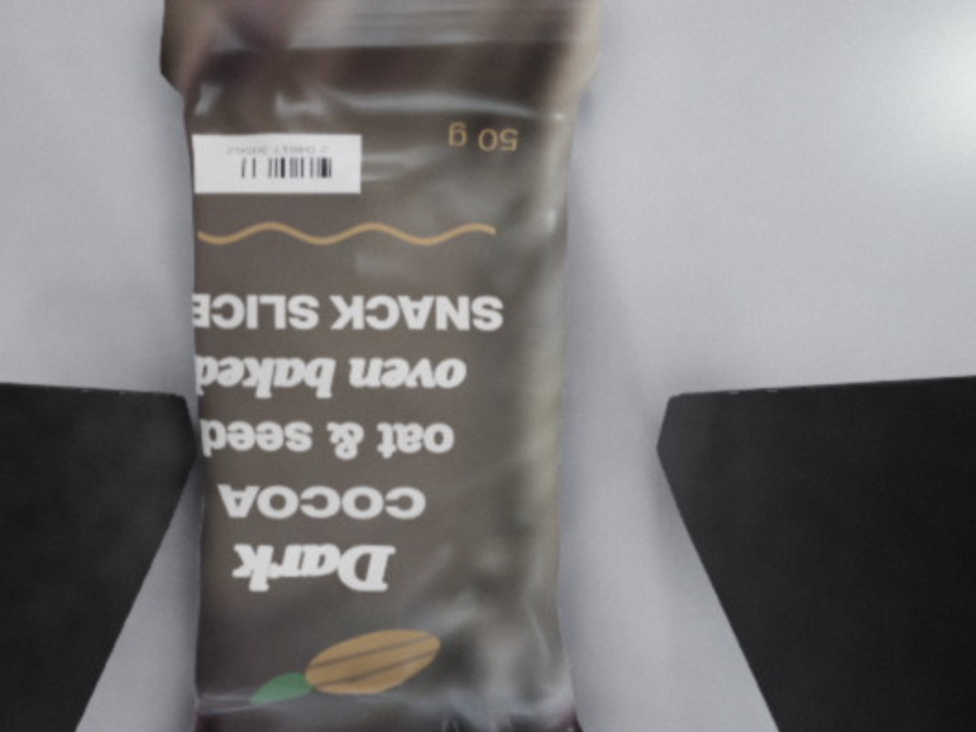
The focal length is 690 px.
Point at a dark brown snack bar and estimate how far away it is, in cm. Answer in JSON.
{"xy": [398, 198], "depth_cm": 10.0}
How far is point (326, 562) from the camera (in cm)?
10.6
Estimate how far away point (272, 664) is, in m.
0.11
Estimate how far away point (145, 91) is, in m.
0.11
